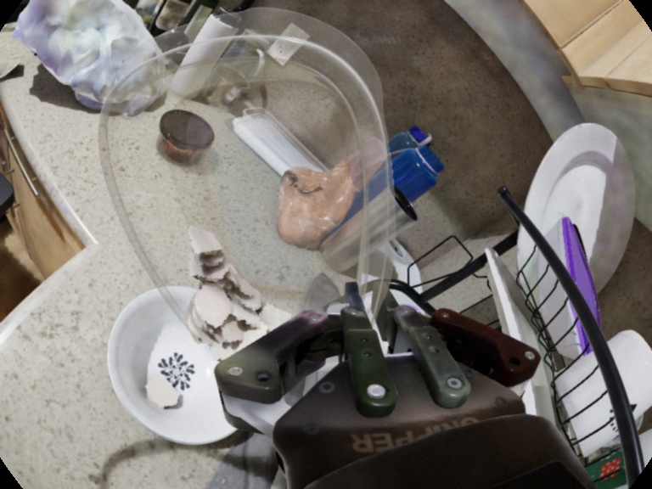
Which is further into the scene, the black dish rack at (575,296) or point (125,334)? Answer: point (125,334)
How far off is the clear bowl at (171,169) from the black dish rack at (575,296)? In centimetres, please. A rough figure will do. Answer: 28
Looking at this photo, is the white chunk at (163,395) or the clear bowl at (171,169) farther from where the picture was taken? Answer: white chunk
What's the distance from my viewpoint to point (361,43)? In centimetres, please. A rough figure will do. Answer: 54
